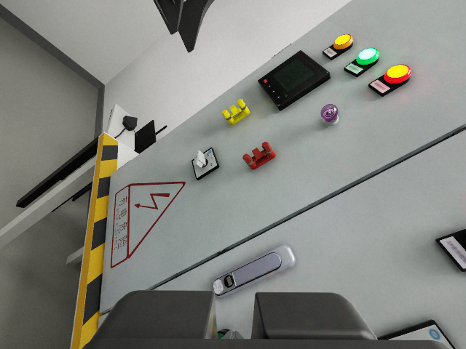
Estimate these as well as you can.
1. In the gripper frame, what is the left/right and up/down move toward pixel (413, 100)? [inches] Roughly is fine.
9 in to the right, 7 in up.
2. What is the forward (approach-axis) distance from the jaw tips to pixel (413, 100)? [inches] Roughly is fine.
7 in.
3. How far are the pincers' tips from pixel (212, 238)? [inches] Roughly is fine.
7 in.
